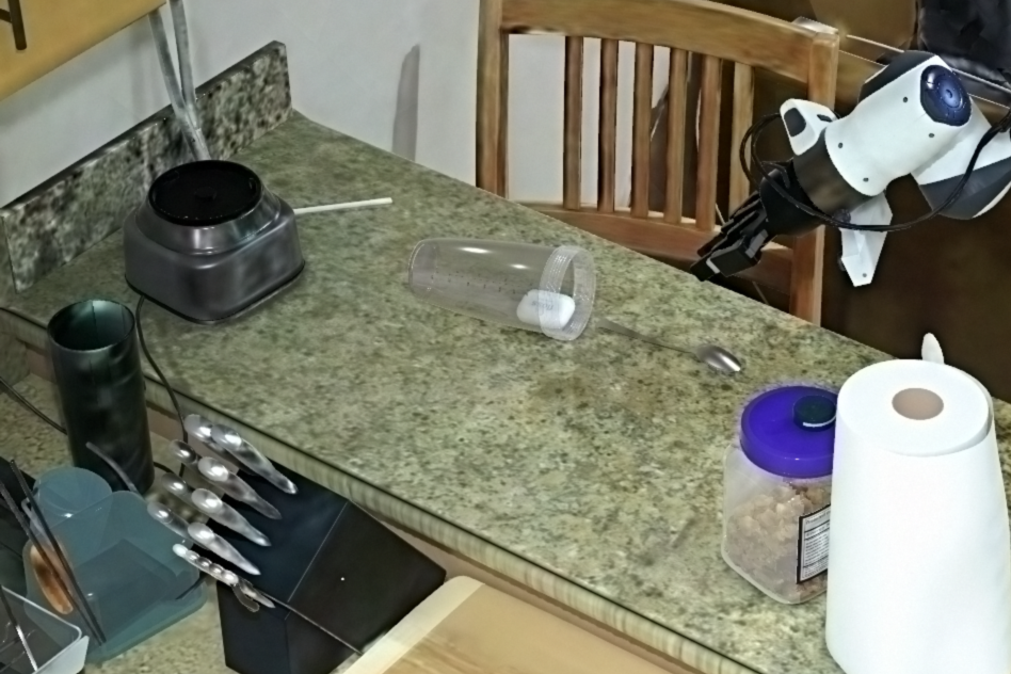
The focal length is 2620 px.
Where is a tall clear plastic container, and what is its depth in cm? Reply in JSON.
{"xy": [466, 273], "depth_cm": 282.7}
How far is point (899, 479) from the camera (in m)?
2.27
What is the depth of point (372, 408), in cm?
275.5
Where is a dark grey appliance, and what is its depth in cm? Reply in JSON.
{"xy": [226, 258], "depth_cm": 283.0}
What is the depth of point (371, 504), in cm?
266.4
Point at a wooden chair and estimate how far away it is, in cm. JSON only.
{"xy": [571, 5], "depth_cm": 332.5}
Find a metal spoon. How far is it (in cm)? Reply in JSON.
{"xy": [703, 353], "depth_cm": 281.0}
